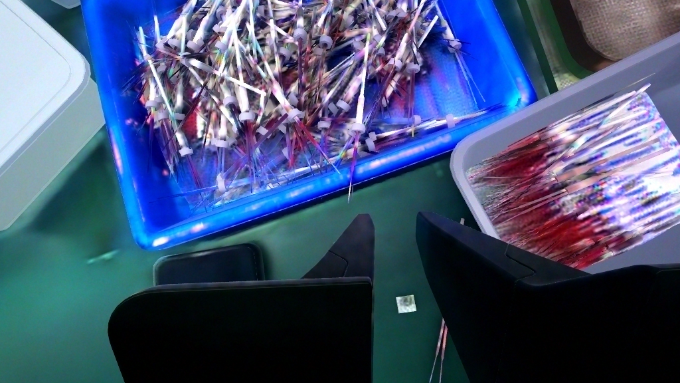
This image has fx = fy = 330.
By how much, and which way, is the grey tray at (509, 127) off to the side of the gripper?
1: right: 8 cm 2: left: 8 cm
1
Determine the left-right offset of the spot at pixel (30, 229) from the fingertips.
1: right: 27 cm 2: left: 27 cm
2
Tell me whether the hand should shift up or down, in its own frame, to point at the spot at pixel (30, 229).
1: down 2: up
1
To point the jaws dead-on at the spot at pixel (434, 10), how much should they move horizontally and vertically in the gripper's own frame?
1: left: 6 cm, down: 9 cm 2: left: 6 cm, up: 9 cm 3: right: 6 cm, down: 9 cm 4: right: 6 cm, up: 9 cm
4
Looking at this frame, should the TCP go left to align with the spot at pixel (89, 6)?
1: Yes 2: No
1
